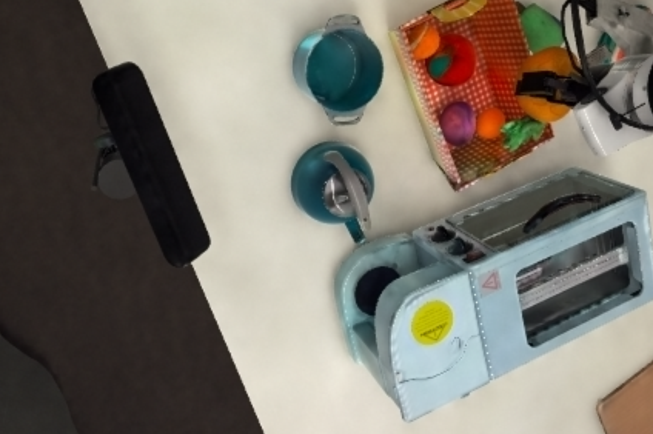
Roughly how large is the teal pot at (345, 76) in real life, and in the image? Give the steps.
Actual size ≈ 12.3 cm
Opposite edges: (310, 33), (372, 98)
Size in the image = √((372 - 310)² + (98 - 33)²) = 90 px
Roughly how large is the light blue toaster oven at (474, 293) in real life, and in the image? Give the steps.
Actual size ≈ 49.5 cm
Opposite edges: (348, 351), (648, 214)
Size in the image = √((648 - 348)² + (351 - 214)²) = 330 px
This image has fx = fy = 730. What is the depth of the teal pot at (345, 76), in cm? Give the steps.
Distance = focal length · actual size / size in the image = 730 · 12.3 / 90 = 99.8 cm
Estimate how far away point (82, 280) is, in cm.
173.1
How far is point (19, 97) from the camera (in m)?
1.60
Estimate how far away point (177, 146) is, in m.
1.00
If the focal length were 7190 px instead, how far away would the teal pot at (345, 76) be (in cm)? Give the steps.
Distance = focal length · actual size / size in the image = 7190 · 12.3 / 90 = 982.6 cm
